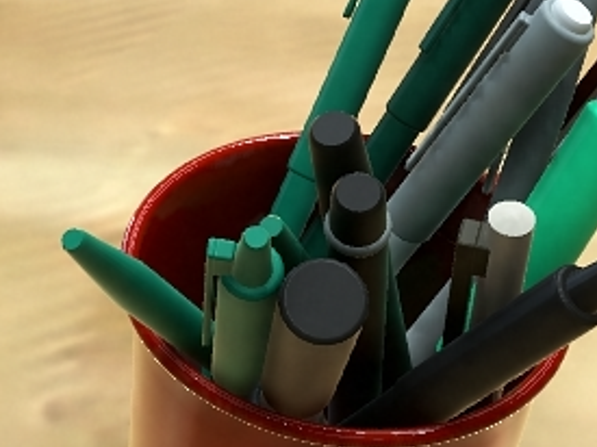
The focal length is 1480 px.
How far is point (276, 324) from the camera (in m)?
0.211
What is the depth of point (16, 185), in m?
0.406
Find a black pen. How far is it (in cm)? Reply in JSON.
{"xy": [567, 289], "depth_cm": 22.4}
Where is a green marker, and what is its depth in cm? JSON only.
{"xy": [174, 317], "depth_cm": 24.0}
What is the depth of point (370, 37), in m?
0.290
